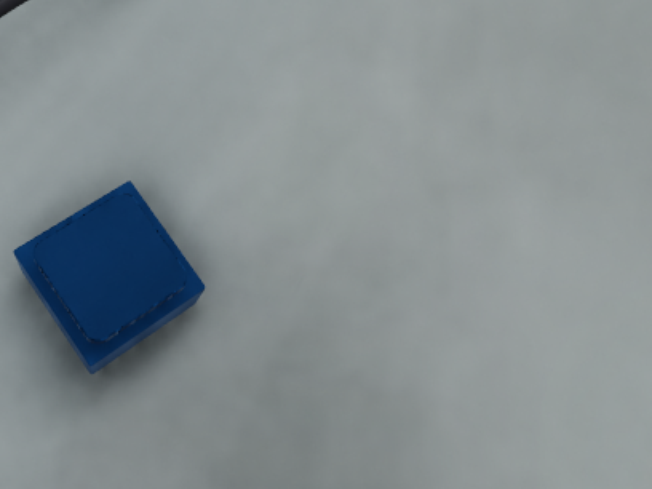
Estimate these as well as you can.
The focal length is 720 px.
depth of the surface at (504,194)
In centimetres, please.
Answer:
Estimated at 21.9 centimetres.
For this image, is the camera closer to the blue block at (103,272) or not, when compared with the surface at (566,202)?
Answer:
yes
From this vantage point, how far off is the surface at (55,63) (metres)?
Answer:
Estimated at 0.189 metres.
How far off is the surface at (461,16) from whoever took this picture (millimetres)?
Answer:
Looks like 232 millimetres.
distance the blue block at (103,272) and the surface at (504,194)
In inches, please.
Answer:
I get 4.8 inches.
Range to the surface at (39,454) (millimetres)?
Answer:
It's about 162 millimetres away.
